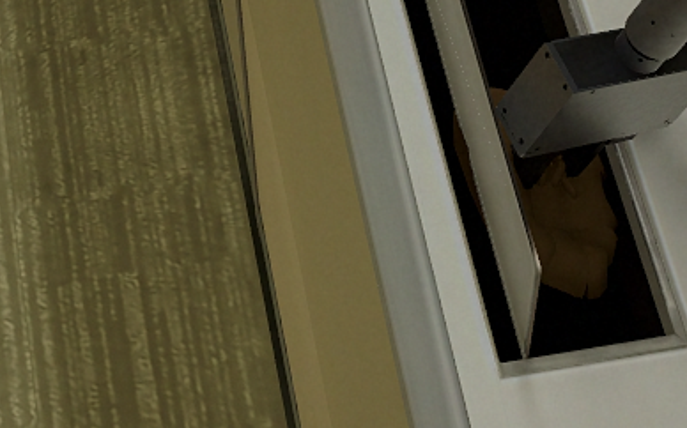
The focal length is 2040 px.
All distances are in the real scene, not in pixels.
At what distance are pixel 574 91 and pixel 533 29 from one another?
349 millimetres

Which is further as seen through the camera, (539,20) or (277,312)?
(277,312)

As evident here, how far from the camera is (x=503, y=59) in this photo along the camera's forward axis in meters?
1.718

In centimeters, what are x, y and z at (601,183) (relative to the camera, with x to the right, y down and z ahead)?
(19.9, -2.4, 157.8)

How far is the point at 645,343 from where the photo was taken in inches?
56.79

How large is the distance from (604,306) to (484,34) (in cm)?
28.7

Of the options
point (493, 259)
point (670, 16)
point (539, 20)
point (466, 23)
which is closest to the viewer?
point (670, 16)

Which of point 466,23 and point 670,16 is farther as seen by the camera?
point 466,23

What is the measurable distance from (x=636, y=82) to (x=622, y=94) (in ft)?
0.048

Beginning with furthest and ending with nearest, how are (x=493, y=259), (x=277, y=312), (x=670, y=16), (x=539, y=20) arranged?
(x=277, y=312) → (x=539, y=20) → (x=493, y=259) → (x=670, y=16)

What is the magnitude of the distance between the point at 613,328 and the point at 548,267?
0.094 meters

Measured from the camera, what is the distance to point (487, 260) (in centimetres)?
160.1

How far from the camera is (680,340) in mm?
1444

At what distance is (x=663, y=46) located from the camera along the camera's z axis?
1.400 m

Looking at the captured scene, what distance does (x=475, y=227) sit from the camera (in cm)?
161.9

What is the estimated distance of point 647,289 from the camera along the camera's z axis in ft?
4.966

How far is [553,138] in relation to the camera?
1.451m

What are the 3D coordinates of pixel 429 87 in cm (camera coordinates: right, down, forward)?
(7.2, -10.5, 170.2)

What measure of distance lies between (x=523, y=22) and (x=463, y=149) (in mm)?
222

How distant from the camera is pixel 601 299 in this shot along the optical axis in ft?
5.177

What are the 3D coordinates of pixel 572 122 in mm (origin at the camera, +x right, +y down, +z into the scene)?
(161, -64, 1440)

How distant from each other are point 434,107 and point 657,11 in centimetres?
34.0
